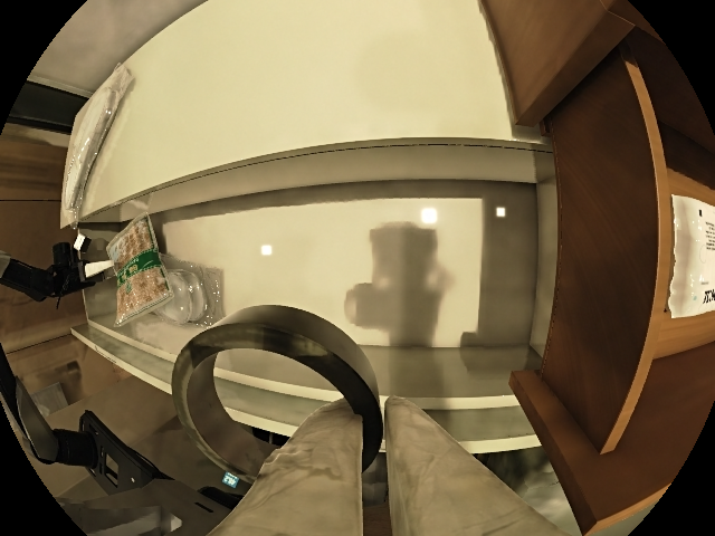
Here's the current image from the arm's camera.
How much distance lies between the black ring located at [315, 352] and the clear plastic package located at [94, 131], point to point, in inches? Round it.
22 inches.

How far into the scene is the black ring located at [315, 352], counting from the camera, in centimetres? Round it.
6 centimetres.

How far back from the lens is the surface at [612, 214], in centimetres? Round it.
9 centimetres.

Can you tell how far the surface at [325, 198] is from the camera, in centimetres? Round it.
41 centimetres.

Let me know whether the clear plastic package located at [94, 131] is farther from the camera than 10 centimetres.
Yes.

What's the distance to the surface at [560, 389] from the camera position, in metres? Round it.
0.13 metres.

